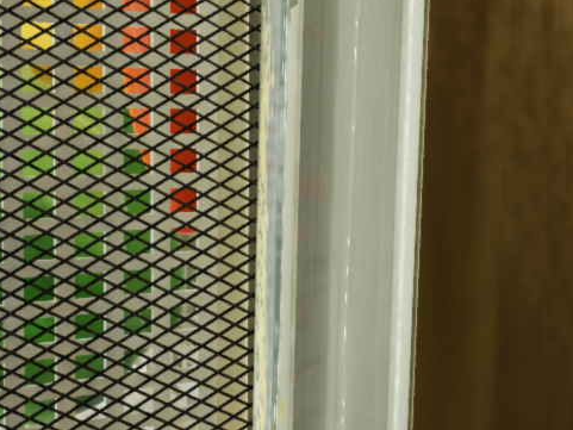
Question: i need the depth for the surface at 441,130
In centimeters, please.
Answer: Around 22.8 centimeters.

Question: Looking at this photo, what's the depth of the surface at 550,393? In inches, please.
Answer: Around 7.8 inches.

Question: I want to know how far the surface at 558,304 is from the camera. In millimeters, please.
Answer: Around 194 millimeters.

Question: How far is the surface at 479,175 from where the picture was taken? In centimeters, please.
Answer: Around 21.6 centimeters.

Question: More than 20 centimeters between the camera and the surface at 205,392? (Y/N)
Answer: Y.

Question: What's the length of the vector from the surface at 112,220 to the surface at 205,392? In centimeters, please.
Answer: Around 5.6 centimeters.

